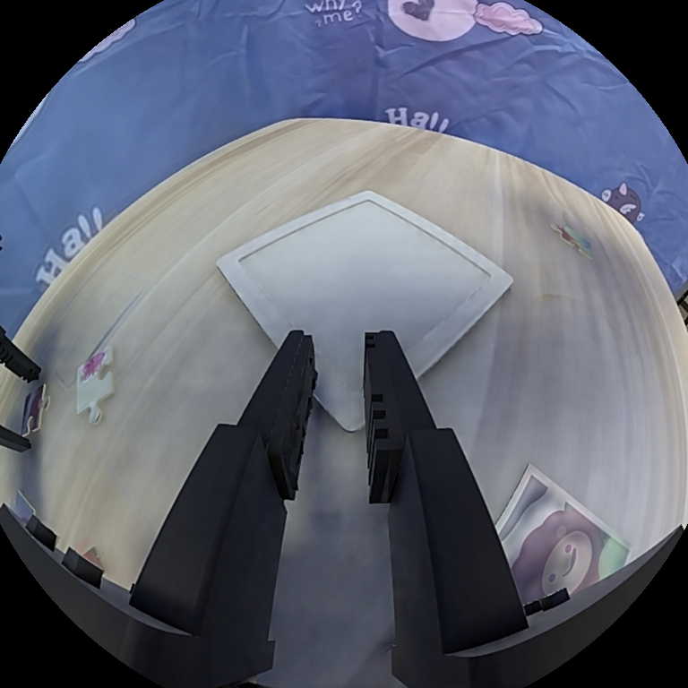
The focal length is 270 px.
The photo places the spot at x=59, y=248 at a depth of 5.7 inches.
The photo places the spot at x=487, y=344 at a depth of 3.9 inches.
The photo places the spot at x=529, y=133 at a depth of 9.3 inches.
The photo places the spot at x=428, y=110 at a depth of 10.9 inches.
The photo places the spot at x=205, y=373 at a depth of 3.8 inches.
